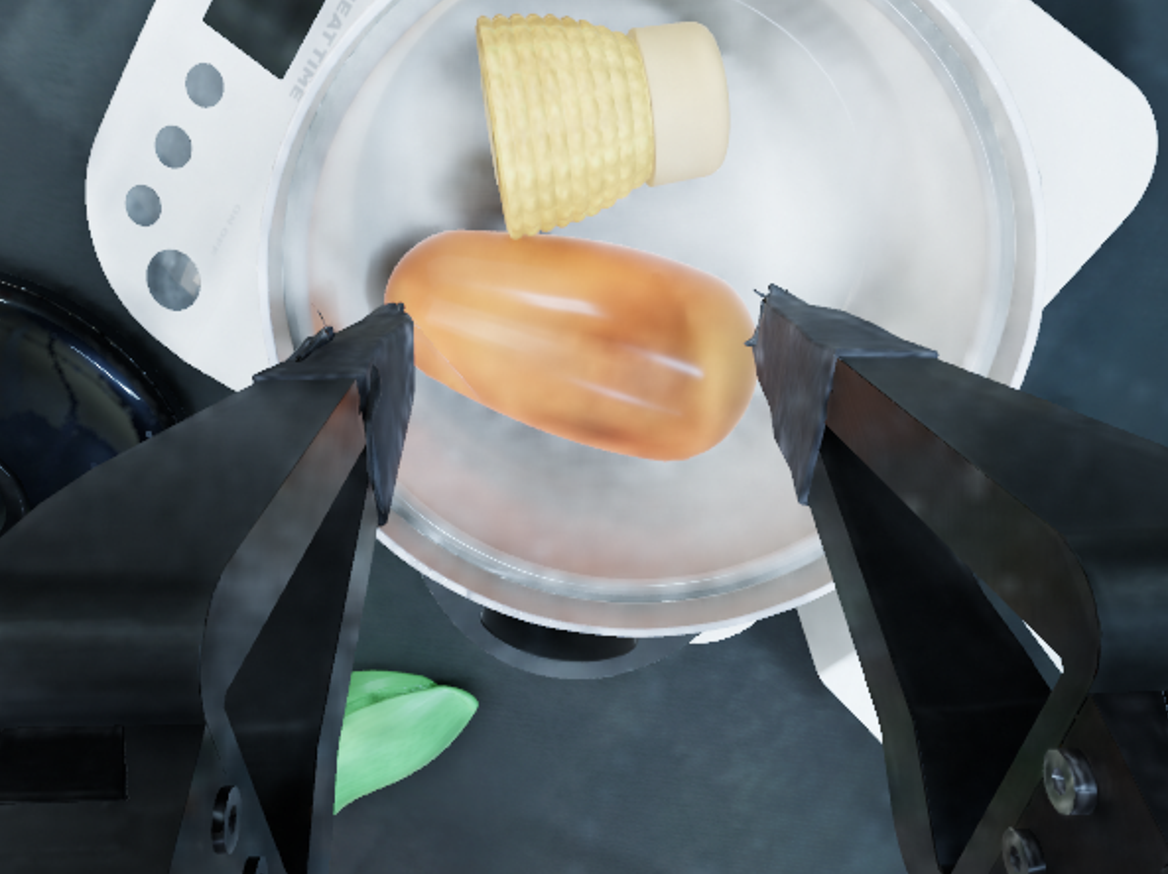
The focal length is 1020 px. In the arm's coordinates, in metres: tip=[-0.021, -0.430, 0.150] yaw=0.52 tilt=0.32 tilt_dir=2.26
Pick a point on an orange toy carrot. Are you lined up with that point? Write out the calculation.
Orange toy carrot: at (635, 376)
Where the gripper would land: (581, 207)
Offset right in the picture ~ 0.010 m
Offset up in the picture ~ -0.019 m
Picture right, in the arm's axes = (cos(yaw), sin(yaw)) = (cos(0.52), sin(0.52)) = (0.868, 0.497)
Picture up, in the arm's axes = (-sin(yaw), cos(yaw)) = (-0.497, 0.868)
Move = offset right * picture right + offset up * picture up = 0.010 * (0.868, 0.497) + (-0.019) * (-0.497, 0.868) = (0.018, -0.012) m
Target = tip + move = (-0.021, -0.430) + (0.018, -0.012) = (-0.003, -0.442) m
Length of the move = sqrt(0.018**2 + (-0.012)**2) = 0.022 m
Lined up (within 0.02 m)? 0.022 >= 0.02, so no
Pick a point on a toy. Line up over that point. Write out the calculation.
Toy: at (615, 138)
Where the gripper would land: (581, 207)
Offset right in the picture ~ 0.005 m
Offset up in the picture ~ 0.019 m
Picture right, in the arm's axes = (cos(yaw), sin(yaw)) = (cos(0.52), sin(0.52)) = (0.868, 0.497)
Picture up, in the arm's axes = (-sin(yaw), cos(yaw)) = (-0.497, 0.868)
Move = offset right * picture right + offset up * picture up = 0.005 * (0.868, 0.497) + 0.019 * (-0.497, 0.868) = (-0.005, 0.019) m
Target = tip + move = (-0.021, -0.430) + (-0.005, 0.019) = (-0.026, -0.411) m
Length of the move = sqrt((-0.005)**2 + 0.019**2) = 0.01965 m
Lined up before moving (within 0.02 m)? 0.01965 < 0.02, so yes
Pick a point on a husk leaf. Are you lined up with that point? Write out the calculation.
Husk leaf: at (373, 691)
Where the gripper would land: (581, 207)
Offset right in the picture ~ -0.057 m
Offset up in the picture ~ -0.145 m
Picture right, in the arm's axes = (cos(yaw), sin(yaw)) = (cos(0.52), sin(0.52)) = (0.868, 0.497)
Picture up, in the arm's axes = (-sin(yaw), cos(yaw)) = (-0.497, 0.868)
Move = offset right * picture right + offset up * picture up = -0.057 * (0.868, 0.497) + (-0.145) * (-0.497, 0.868) = (0.023, -0.154) m
Target = tip + move = (-0.021, -0.430) + (0.023, -0.154) = (0.002, -0.584) m
Length of the move = sqrt(0.023**2 + (-0.154)**2) = 0.156 m
Lined up (within 0.02 m)? 0.156 >= 0.02, so no
